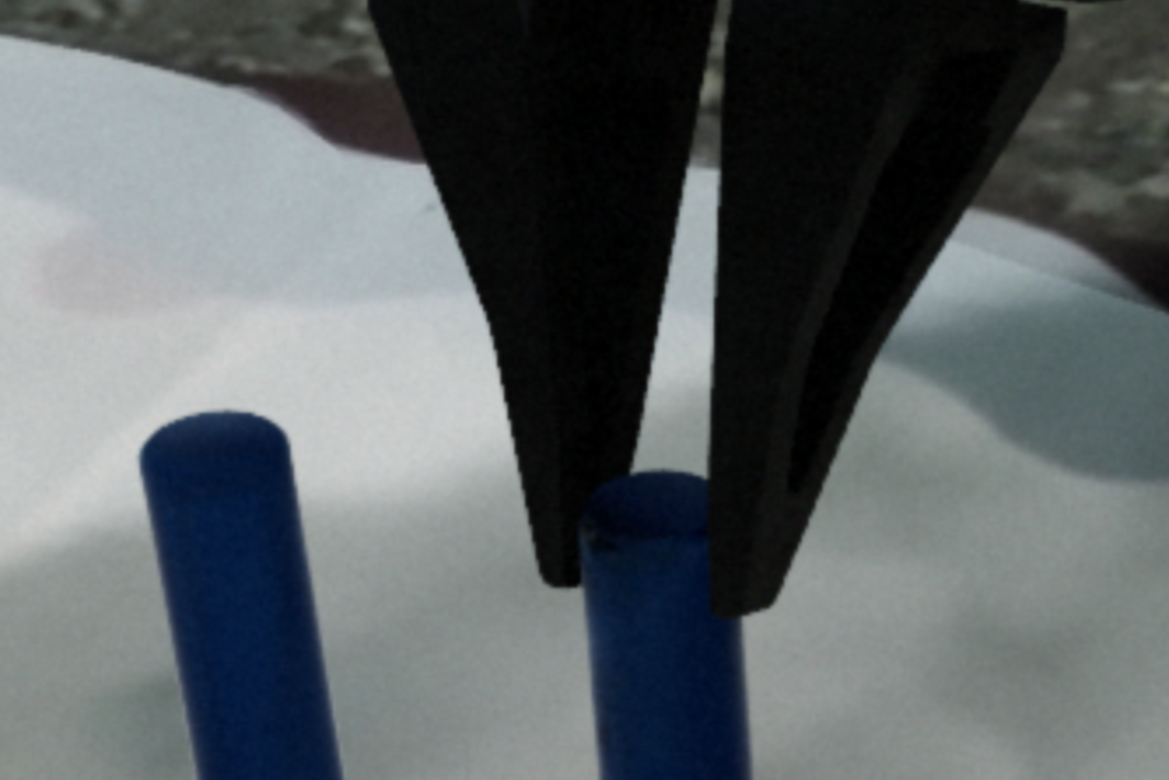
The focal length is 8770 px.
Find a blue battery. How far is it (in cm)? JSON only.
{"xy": [659, 519], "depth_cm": 102.0}
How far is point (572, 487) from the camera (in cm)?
102.0
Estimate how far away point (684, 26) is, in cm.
104.0
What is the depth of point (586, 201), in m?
1.038
